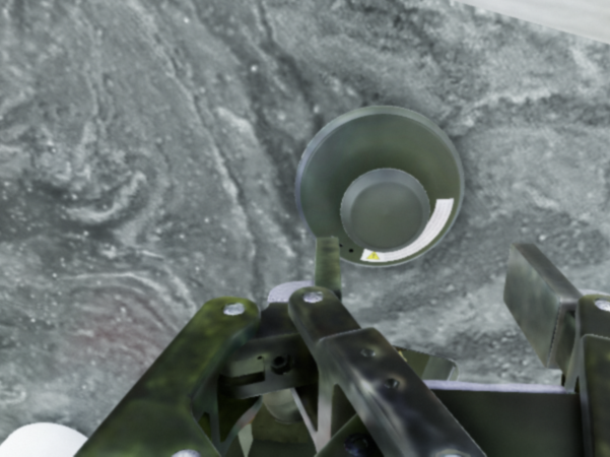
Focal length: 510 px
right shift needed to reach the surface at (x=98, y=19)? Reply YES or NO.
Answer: NO
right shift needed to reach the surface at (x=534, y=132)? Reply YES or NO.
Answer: YES
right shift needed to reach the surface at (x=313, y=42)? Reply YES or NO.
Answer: NO
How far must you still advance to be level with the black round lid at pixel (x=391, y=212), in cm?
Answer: About 4.7 cm, forward only.
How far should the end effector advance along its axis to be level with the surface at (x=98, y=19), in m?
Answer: 0.093 m along the approach axis.
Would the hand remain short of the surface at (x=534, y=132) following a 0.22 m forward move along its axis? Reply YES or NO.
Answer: NO
